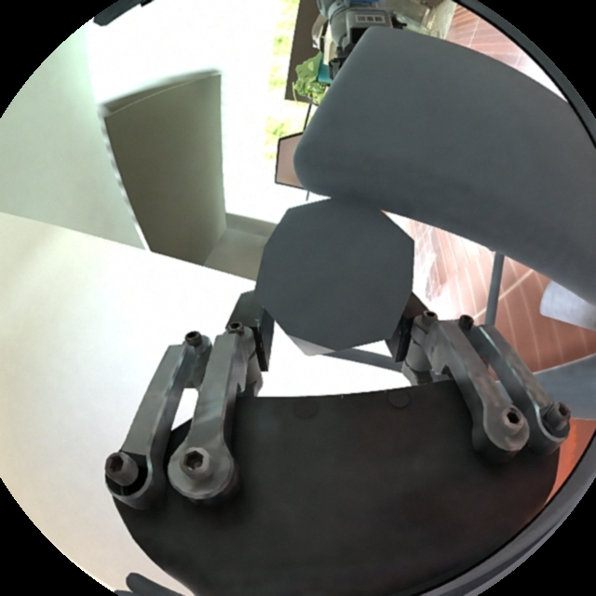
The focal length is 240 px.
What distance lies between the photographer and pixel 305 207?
7.6 centimetres

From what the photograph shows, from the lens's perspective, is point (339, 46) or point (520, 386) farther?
point (339, 46)

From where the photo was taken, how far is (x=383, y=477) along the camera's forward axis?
0.097ft

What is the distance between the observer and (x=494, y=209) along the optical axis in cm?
5.2

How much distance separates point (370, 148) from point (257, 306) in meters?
0.067

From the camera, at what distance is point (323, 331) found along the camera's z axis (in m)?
0.067

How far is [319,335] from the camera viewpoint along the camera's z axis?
67 millimetres

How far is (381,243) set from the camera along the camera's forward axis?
2.72 inches

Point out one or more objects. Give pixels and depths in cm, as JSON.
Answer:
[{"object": "blue-grey stool", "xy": [469, 161], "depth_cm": 5.4}]

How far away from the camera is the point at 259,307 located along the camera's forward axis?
0.286ft

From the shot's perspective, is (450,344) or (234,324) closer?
(450,344)

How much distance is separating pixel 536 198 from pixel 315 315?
0.088 meters

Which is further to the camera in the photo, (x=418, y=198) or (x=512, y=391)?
(x=418, y=198)

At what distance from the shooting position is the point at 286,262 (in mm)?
73

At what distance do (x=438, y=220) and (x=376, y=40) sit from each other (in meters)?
0.131

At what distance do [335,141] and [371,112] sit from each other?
21mm

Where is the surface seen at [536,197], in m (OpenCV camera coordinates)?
(0.081, -0.034, 0.047)

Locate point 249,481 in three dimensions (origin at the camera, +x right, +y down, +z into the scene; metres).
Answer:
(-0.008, 0.030, 0.030)
